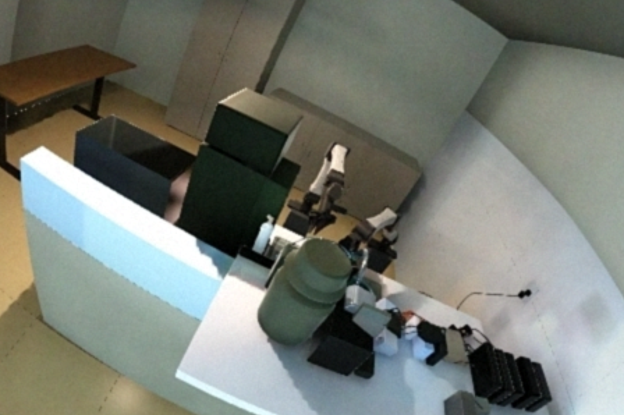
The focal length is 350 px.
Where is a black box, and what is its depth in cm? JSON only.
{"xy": [343, 341], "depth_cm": 79.6}
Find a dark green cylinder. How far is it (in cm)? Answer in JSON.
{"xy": [289, 312], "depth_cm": 79.6}
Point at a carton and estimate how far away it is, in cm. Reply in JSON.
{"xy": [463, 414], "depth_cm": 81.9}
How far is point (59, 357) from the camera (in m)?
1.36
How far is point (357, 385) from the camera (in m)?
0.86
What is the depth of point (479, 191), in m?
2.56
